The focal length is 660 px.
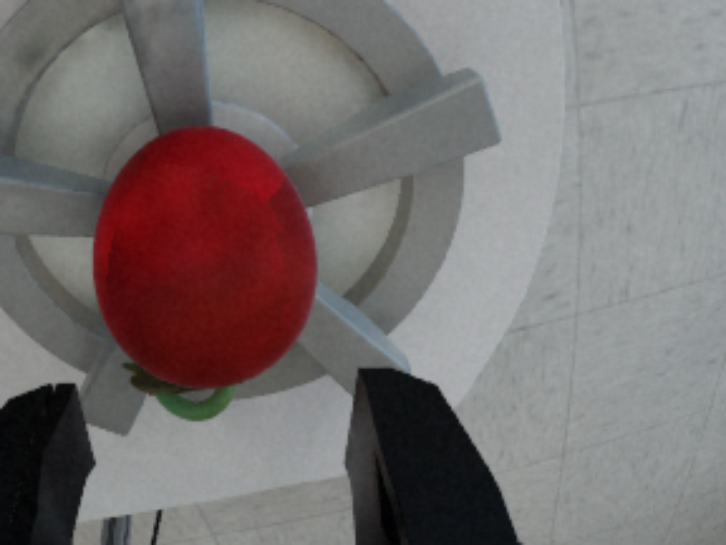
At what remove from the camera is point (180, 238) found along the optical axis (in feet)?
0.367

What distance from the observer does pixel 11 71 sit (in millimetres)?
130

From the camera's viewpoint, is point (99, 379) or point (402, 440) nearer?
point (402, 440)

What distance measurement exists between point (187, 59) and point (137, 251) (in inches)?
1.63

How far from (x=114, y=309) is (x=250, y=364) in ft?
0.094

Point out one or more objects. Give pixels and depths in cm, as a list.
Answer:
- red toy (207,271): 11.4 cm

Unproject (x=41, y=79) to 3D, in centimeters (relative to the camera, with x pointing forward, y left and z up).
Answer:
(14.2, 7.6, 4.8)

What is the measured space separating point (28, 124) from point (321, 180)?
0.243 feet

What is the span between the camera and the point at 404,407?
107mm

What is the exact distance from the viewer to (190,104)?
13.1 centimetres

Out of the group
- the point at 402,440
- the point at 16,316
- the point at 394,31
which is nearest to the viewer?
the point at 402,440

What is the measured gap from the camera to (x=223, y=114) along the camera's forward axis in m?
0.147

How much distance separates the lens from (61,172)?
140 mm

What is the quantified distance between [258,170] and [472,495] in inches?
2.70

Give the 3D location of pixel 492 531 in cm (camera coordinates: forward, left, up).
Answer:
(8.7, -1.9, -3.5)

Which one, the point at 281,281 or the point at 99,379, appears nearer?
the point at 281,281

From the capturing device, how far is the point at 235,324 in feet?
0.390

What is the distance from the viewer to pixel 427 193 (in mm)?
169
